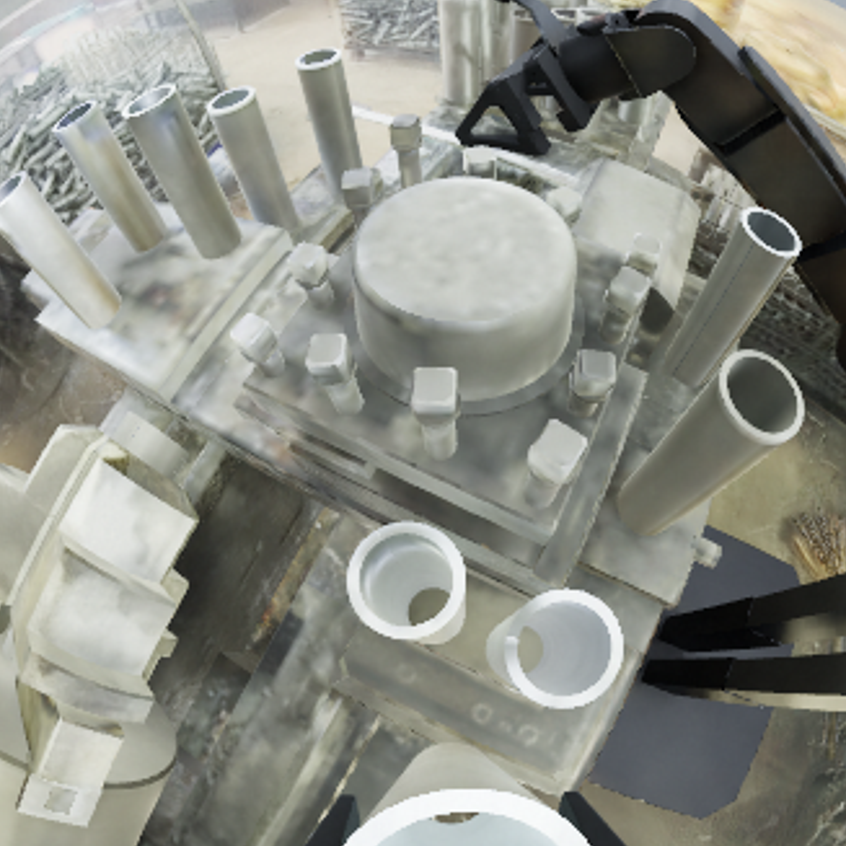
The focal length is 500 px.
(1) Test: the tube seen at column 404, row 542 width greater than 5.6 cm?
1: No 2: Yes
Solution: 1
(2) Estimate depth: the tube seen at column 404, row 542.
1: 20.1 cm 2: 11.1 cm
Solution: 1
